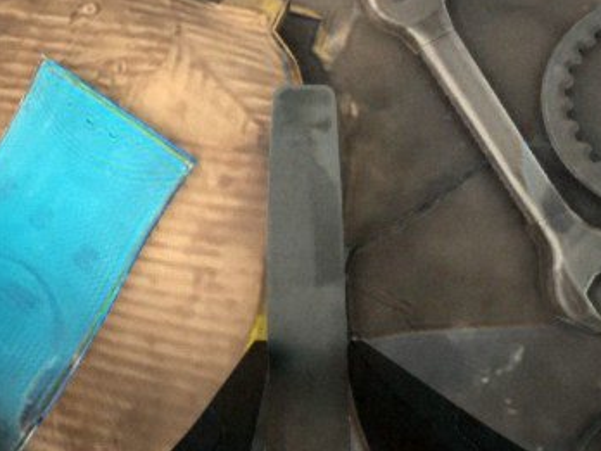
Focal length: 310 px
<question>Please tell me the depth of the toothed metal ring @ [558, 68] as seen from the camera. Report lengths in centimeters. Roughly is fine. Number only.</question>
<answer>19</answer>
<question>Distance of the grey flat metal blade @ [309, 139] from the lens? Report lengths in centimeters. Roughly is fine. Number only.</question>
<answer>12</answer>
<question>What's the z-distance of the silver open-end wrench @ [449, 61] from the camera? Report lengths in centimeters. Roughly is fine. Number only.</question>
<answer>18</answer>
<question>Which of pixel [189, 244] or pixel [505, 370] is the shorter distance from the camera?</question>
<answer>pixel [189, 244]</answer>
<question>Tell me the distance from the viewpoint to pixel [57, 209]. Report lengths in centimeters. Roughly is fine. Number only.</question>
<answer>13</answer>
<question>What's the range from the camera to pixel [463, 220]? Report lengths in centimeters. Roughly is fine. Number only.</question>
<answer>18</answer>
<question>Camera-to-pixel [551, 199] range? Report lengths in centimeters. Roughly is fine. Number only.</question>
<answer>18</answer>
